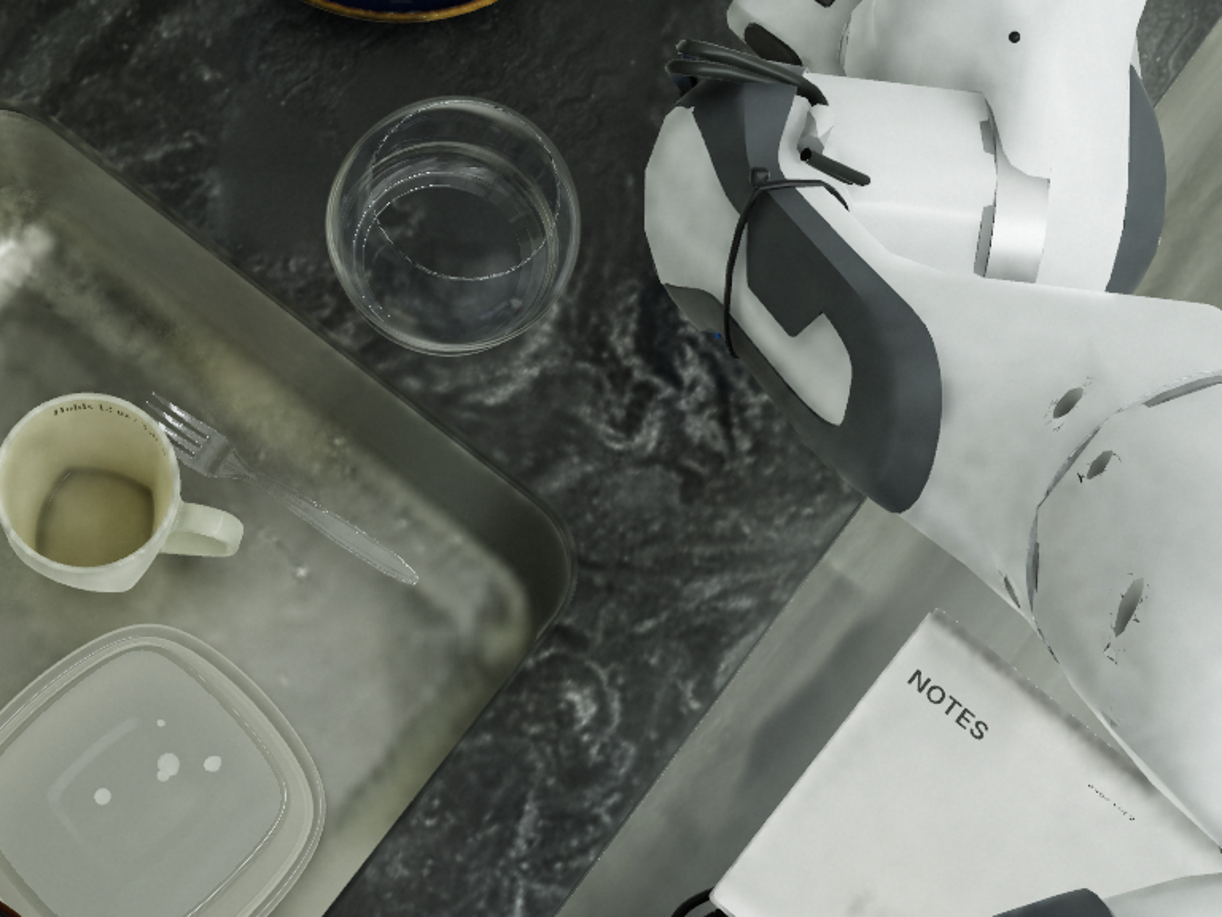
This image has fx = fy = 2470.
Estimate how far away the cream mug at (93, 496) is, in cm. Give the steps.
True span ≈ 9.8 cm
Edges: (24, 415), (150, 564)
Apparent span = √((150 - 24)² + (564 - 415)²) = 195 px
Depth = focal length · true span / apparent span = 2470 · 9.8 / 195 = 124.1 cm
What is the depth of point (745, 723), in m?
2.073
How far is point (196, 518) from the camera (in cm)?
123.5
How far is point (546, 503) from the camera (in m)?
1.209
